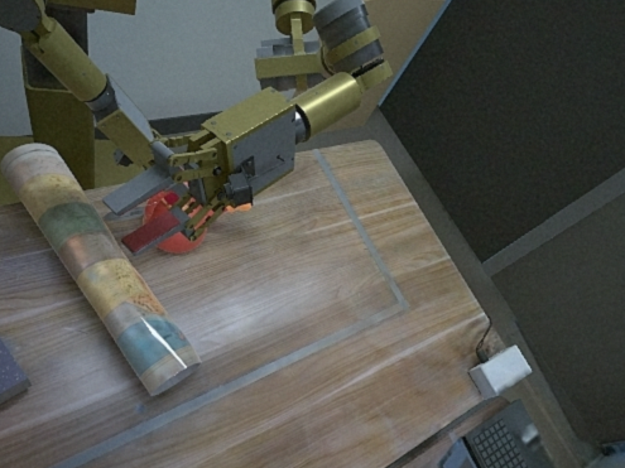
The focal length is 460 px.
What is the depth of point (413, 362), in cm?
102.7
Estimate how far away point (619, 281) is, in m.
1.997
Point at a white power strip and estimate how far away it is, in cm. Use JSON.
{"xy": [499, 380], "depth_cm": 103.6}
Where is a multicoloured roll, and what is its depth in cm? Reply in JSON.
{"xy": [76, 218], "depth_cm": 77.6}
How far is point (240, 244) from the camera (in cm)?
99.1
